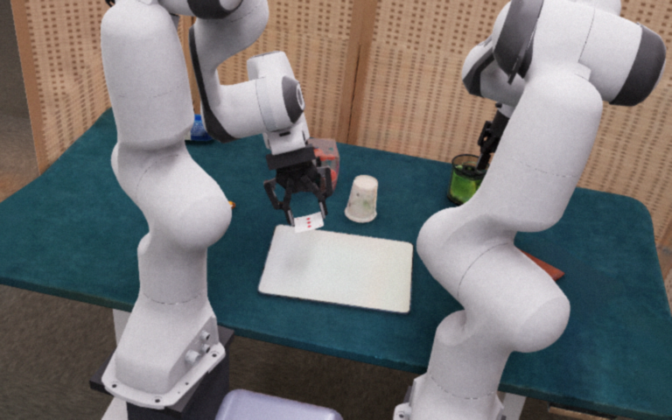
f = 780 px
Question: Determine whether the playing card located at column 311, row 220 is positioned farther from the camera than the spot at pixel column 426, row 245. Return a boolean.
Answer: True

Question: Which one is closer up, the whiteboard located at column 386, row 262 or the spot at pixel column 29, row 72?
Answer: The whiteboard located at column 386, row 262

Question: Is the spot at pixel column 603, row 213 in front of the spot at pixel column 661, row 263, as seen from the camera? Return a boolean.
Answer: True

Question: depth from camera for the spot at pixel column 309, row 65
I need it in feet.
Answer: 7.6 ft

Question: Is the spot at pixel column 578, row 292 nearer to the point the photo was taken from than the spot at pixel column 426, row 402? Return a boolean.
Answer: False

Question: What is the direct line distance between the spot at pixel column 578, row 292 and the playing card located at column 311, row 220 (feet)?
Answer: 1.9 ft

